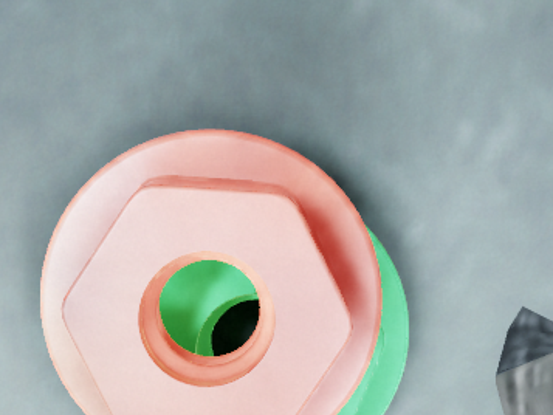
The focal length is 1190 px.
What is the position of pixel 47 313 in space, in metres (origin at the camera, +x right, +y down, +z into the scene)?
(-0.023, 0.011, 0.118)

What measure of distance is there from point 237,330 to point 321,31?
1.37 inches

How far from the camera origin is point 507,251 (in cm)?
13.4

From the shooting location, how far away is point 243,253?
0.107m

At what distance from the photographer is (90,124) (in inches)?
5.20

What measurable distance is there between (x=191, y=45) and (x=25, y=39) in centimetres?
1.8

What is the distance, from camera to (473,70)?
0.435ft

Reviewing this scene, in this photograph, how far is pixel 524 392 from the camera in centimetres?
7.8

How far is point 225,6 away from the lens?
131 mm

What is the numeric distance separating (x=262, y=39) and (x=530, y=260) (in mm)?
39

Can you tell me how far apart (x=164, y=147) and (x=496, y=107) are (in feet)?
0.129

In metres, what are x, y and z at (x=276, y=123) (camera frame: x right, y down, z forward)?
(0.000, -0.009, 0.133)

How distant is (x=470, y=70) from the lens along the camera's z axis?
0.435ft

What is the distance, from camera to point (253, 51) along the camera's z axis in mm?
132
